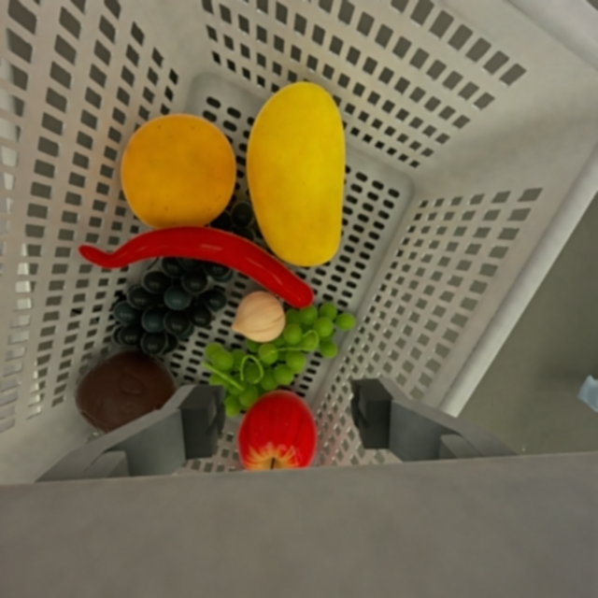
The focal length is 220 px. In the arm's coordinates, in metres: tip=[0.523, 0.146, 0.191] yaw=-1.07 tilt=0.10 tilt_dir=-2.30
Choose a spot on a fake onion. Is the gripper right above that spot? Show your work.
Fake onion: pixel (266, 311)
Going straight down, the gripper lands at: (284, 319)
Error right in the picture ≈ -0.013 m
Error up in the picture ≈ 0.012 m
Picture right, in the arm's axes = (cos(yaw), sin(yaw)) = (cos(-1.07), sin(-1.07)) = (0.480, -0.877)
Picture up, in the arm's axes = (-sin(yaw), cos(yaw)) = (0.877, 0.480)
Move = error right × picture right + error up × picture up = -0.013 × (0.480, -0.877) + 0.012 × (0.877, 0.480) = (0.004, 0.017) m
Target = tip + move = (0.523, 0.146) + (0.004, 0.017) = (0.527, 0.163) m
Length of the move = √(0.004² + 0.017²) = 0.017 m
Lined up (within 0.02 m)? 0.017 < 0.02, so yes
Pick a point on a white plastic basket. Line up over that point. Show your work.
White plastic basket: pixel (553, 118)
Going straight down, the gripper lands at: (284, 319)
Error right in the picture ≈ 0.135 m
Error up in the picture ≈ 0.118 m
Picture right, in the arm's axes = (cos(yaw), sin(yaw)) = (cos(-1.07), sin(-1.07)) = (0.480, -0.877)
Picture up, in the arm's axes = (-sin(yaw), cos(yaw)) = (0.877, 0.480)
Move = error right × picture right + error up × picture up = 0.135 × (0.480, -0.877) + 0.118 × (0.877, 0.480) = (0.168, -0.062) m
Target = tip + move = (0.523, 0.146) + (0.168, -0.062) = (0.691, 0.084) m
Length of the move = √(0.168² + (-0.062)²) = 0.179 m
Lined up to begin with (within 0.02 m)? 0.179 ≥ 0.02, so no
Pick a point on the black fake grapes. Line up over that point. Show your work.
Black fake grapes: pixel (149, 337)
Going straight down, the gripper lands at: (284, 319)
Error right in the picture ≈ -0.104 m
Error up in the picture ≈ -0.009 m
Picture right, in the arm's axes = (cos(yaw), sin(yaw)) = (cos(-1.07), sin(-1.07)) = (0.480, -0.877)
Picture up, in the arm's axes = (-sin(yaw), cos(yaw)) = (0.877, 0.480)
Move = error right × picture right + error up × picture up = -0.104 × (0.480, -0.877) + (-0.009) × (0.877, 0.480) = (-0.058, 0.087) m
Target = tip + move = (0.523, 0.146) + (-0.058, 0.087) = (0.465, 0.233) m
Length of the move = √((-0.058)² + 0.087²) = 0.105 m
Lined up to begin with (within 0.02 m)? 0.105 ≥ 0.02, so no
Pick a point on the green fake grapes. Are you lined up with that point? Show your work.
Green fake grapes: pixel (237, 399)
Going straight down, the gripper lands at: (284, 319)
Error right in the picture ≈ -0.044 m
Error up in the picture ≈ -0.075 m
Picture right, in the arm's axes = (cos(yaw), sin(yaw)) = (cos(-1.07), sin(-1.07)) = (0.480, -0.877)
Picture up, in the arm's axes = (-sin(yaw), cos(yaw)) = (0.877, 0.480)
Move = error right × picture right + error up × picture up = -0.044 × (0.480, -0.877) + (-0.075) × (0.877, 0.480) = (-0.087, 0.003) m
Target = tip + move = (0.523, 0.146) + (-0.087, 0.003) = (0.436, 0.149) m
Length of the move = √((-0.087)² + 0.003²) = 0.087 m
Lined up (within 0.02 m)? 0.087 ≥ 0.02, so no
